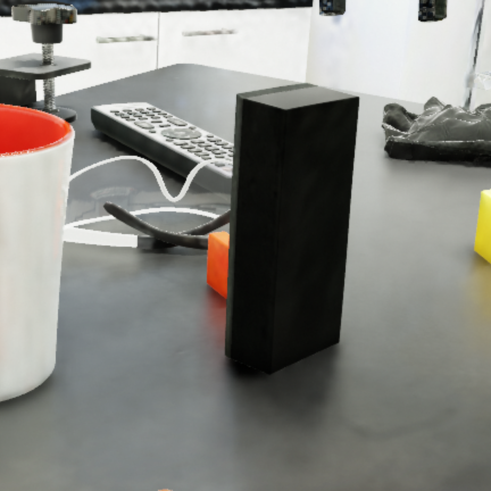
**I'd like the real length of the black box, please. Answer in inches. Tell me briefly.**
Lengthwise, the black box comes in at around 5.2 inches.

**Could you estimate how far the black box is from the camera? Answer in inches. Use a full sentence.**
The distance between the camera and the black box comes out to 20.0 inches.

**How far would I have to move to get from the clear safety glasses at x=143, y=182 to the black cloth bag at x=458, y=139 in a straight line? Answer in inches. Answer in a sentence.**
The direct distance between the clear safety glasses at x=143, y=182 and the black cloth bag at x=458, y=139 works out to 11.4 inches.

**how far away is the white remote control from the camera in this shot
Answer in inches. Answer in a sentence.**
Seen from the camera, the white remote control lies at a depth of 32.5 inches.

